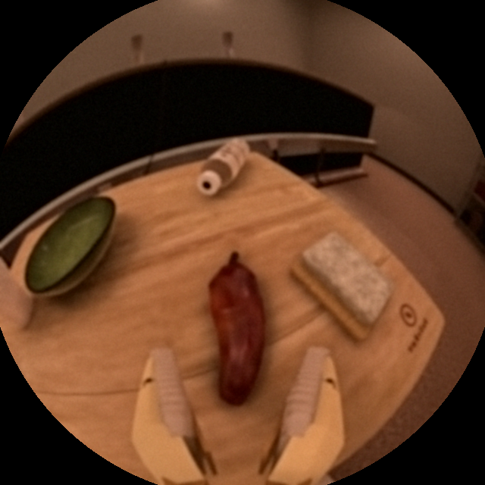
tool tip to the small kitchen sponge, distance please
Around 0.131 m
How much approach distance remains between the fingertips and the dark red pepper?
Around 0.022 m
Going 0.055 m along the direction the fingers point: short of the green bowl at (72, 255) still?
Yes
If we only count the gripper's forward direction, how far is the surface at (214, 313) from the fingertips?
Around 0.034 m
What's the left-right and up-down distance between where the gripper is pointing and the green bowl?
0.285 m to the left, then 0.073 m up
